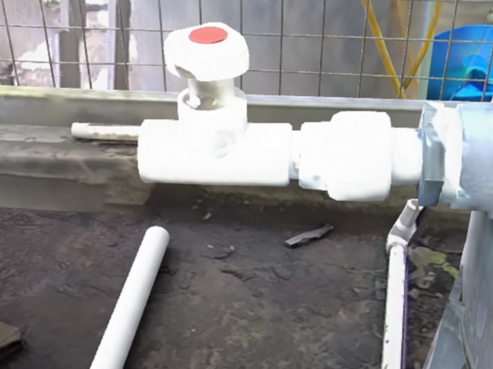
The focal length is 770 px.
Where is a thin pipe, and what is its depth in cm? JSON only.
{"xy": [392, 341], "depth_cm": 83.2}
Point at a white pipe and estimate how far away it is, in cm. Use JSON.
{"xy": [122, 331], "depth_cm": 84.4}
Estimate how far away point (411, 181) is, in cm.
46.5
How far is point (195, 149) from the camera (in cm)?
46.8
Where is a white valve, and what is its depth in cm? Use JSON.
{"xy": [209, 105], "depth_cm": 45.2}
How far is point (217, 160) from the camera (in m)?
0.466
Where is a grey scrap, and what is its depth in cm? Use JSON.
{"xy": [320, 232], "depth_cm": 104.1}
